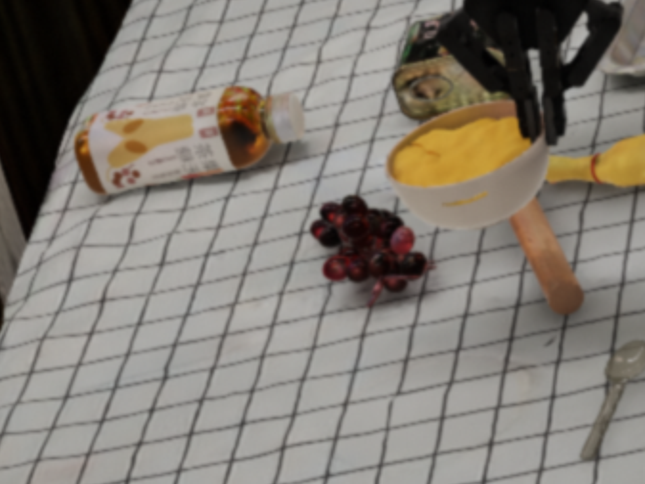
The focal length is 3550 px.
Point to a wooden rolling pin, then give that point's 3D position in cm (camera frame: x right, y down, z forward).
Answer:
(559, 299), at (16.3, 3.9, 244.2)

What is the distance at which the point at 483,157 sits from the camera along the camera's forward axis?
2443 mm

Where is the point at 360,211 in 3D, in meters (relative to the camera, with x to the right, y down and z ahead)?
(0.028, -0.022, 2.588)

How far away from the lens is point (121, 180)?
2856 mm

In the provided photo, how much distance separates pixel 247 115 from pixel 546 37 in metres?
0.499

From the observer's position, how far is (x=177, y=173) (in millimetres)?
2843

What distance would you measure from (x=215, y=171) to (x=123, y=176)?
0.076 metres

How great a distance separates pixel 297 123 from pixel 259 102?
35 mm

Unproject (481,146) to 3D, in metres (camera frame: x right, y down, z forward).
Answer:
(0.110, -0.066, 2.453)

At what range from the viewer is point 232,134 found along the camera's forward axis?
2815 mm

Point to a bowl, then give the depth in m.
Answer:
(517,176), 2.390 m

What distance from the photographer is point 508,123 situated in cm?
246.1

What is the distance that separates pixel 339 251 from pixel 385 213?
0.062 metres

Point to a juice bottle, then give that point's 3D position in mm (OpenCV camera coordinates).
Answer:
(178,144), at (-114, -78, 2828)

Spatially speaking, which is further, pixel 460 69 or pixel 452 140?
pixel 460 69

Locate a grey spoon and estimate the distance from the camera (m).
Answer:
[624,368], 2.353 m

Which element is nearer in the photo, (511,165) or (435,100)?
(511,165)

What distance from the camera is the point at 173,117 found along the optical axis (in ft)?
9.284

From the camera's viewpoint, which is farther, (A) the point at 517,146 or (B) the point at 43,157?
(B) the point at 43,157

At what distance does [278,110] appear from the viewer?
281.5 centimetres

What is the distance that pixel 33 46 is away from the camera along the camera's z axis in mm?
3359
